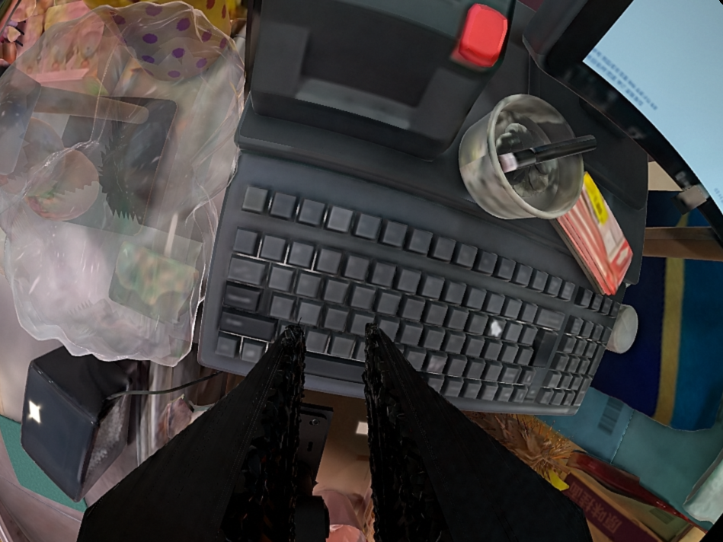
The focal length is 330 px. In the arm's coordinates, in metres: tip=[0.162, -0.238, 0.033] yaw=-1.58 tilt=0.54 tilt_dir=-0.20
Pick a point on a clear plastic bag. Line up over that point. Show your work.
Clear plastic bag: pixel (100, 176)
Going straight down, the gripper lands at: (313, 294)
Offset right in the picture ~ -0.128 m
Offset up in the picture ~ 0.074 m
Picture right, in the arm's axes = (cos(yaw), sin(yaw)) = (cos(-1.58), sin(-1.58)) = (-0.009, -1.000)
Picture up, in the arm's axes = (-sin(yaw), cos(yaw)) = (1.000, -0.009)
Move = offset right * picture right + offset up * picture up = -0.128 * (-0.009, -1.000) + 0.074 * (1.000, -0.009) = (0.075, 0.127) m
Goal = tip + move = (0.162, -0.238) + (0.075, 0.127) = (0.237, -0.111) m
Length of the move = sqrt(0.075**2 + 0.127**2) = 0.147 m
Lined up before moving (within 0.02 m)? 0.147 >= 0.02, so no
